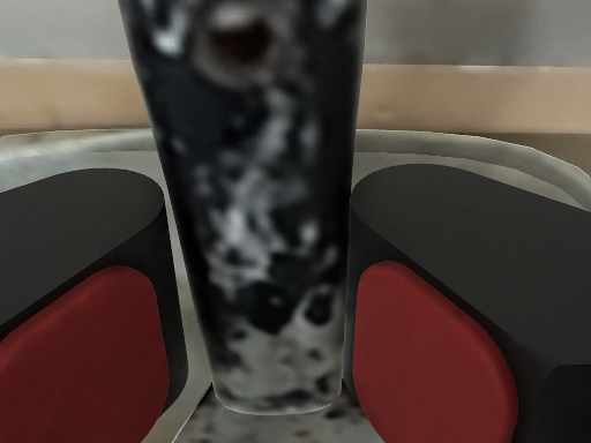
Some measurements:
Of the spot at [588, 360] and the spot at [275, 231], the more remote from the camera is the spot at [275, 231].
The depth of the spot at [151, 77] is 8.7 cm.
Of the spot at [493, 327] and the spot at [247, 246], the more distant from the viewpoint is the spot at [247, 246].
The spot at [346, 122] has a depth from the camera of 9.2 cm.
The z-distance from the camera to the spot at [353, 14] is 8.3 cm.
